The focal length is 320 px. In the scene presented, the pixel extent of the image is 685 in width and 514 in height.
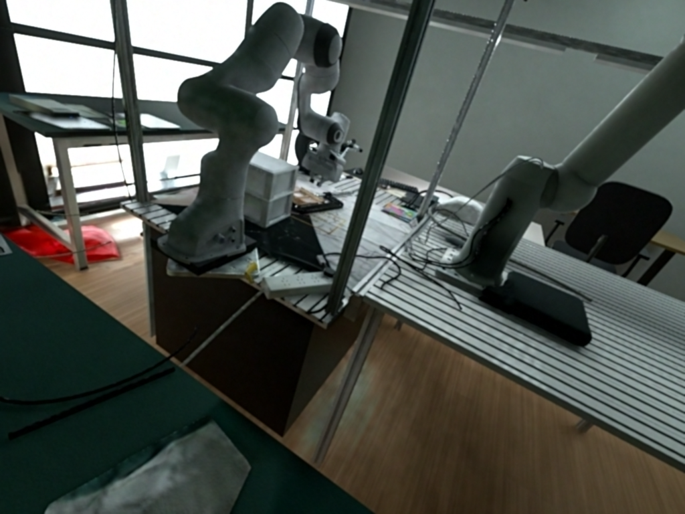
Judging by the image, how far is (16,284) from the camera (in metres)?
0.65

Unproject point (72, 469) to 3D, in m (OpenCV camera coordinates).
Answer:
(-0.357, 0.281, 0.426)

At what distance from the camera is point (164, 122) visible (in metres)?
1.84

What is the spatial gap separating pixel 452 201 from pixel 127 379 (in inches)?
55.02

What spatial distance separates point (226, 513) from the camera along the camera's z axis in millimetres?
423

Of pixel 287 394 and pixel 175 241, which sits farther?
pixel 287 394

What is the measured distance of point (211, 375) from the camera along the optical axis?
1.26 m

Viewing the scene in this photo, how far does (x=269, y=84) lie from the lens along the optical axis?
76.0cm

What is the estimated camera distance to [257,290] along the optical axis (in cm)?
96.6

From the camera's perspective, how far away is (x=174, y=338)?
129.2 cm

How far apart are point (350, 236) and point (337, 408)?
642 mm

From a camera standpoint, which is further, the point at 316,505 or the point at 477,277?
the point at 477,277

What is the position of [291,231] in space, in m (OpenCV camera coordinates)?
(-0.181, -0.090, 1.159)

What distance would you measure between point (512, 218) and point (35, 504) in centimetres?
105.9

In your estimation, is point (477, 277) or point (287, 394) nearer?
point (477, 277)

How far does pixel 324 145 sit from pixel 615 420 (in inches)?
47.26

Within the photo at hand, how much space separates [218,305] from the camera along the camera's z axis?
1081mm
